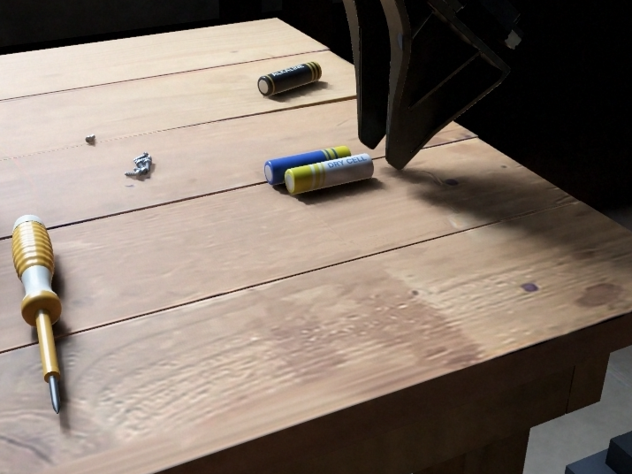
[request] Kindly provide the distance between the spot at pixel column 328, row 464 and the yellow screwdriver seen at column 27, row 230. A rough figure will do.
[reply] 17 centimeters
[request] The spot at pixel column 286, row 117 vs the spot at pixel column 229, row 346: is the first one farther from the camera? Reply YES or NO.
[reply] YES
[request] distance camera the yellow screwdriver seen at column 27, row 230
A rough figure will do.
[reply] 43 centimeters
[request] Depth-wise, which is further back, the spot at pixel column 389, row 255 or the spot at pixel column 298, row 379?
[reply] the spot at pixel column 389, row 255
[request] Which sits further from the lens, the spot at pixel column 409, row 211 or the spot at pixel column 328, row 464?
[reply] the spot at pixel column 409, row 211
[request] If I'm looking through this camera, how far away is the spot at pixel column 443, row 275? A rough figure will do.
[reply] 44 centimeters
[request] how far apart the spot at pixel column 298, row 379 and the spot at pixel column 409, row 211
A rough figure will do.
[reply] 15 centimeters
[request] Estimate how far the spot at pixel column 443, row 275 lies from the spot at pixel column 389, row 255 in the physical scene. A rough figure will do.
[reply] 3 centimeters
